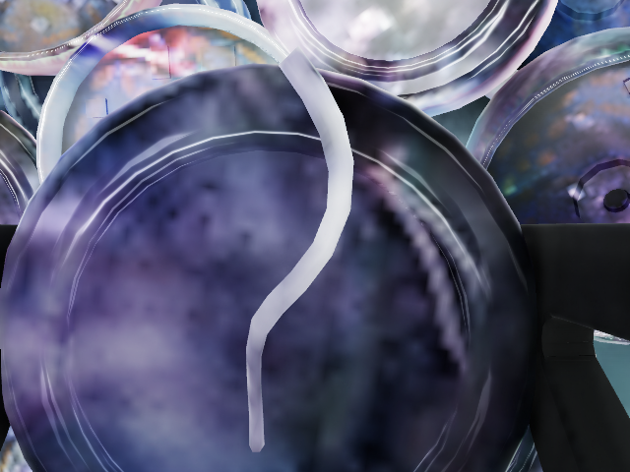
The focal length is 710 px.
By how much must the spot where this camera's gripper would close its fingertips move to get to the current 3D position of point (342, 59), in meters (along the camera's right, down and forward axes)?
(0.011, -0.041, 0.053)

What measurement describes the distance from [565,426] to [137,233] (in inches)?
1.98

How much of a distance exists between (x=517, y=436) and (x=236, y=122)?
0.048 metres

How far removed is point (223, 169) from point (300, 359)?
23 mm

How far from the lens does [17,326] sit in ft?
0.264

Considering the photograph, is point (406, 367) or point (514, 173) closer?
point (406, 367)

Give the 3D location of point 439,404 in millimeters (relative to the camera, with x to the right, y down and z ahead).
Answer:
(14, 19, 82)

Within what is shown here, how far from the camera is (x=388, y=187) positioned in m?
0.079

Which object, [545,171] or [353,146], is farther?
[545,171]

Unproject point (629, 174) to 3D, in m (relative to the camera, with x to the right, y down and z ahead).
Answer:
(0.062, -0.012, 0.141)

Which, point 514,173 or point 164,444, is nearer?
point 164,444

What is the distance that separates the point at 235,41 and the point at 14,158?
54 mm

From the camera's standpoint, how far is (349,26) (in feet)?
0.479

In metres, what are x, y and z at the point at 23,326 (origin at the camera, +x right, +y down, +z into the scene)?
(-0.033, 0.010, 0.080)

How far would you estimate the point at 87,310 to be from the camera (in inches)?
3.19

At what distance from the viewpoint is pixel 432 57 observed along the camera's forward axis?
13.9cm

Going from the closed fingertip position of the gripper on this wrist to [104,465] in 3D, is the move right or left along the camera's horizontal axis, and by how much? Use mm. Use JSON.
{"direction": "left", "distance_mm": 19}

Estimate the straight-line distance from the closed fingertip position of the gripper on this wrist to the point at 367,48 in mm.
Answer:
70

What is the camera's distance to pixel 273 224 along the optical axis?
80 mm

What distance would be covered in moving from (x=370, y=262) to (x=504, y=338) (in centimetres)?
1.7

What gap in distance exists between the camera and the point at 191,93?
0.259 feet

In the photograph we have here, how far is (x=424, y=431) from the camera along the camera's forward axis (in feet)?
0.268

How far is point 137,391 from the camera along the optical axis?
0.267 ft

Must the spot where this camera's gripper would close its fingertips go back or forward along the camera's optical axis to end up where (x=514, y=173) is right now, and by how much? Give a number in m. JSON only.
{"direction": "forward", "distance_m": 0.054}
